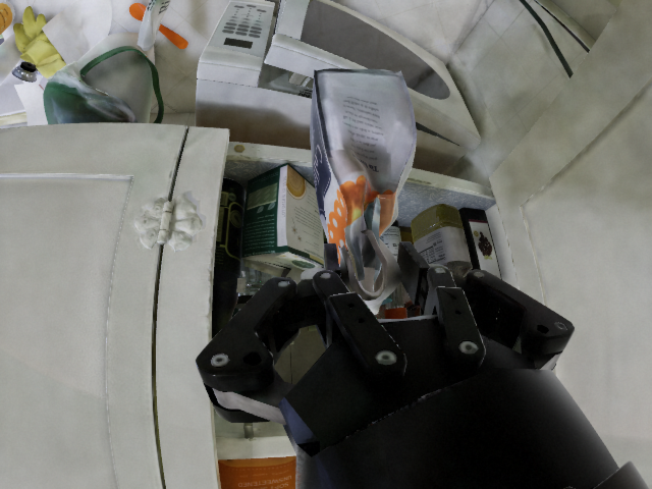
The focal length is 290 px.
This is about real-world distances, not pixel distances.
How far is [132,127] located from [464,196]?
0.455 m

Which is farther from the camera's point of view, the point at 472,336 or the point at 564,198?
the point at 564,198

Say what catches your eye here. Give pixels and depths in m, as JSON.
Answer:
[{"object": "crumpled bag", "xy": [348, 119], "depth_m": 0.176}]

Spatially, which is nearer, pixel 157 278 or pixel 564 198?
pixel 157 278

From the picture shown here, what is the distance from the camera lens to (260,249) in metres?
0.289

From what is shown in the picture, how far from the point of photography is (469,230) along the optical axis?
42.4cm

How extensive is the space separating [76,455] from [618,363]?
19.71 inches

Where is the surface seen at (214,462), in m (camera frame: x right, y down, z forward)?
(-0.088, 0.171, 0.170)

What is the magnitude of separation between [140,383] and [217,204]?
170 mm

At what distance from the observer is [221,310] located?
284mm

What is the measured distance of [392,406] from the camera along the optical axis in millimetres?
64

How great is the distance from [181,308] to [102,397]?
0.360 ft

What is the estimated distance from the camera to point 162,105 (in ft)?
1.656

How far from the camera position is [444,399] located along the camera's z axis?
4.1 cm

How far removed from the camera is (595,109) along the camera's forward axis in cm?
17.4

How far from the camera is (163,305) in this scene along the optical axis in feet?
0.671

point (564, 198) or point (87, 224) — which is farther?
point (564, 198)

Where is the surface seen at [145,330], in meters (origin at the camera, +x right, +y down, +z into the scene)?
(-0.144, 0.068, 0.192)
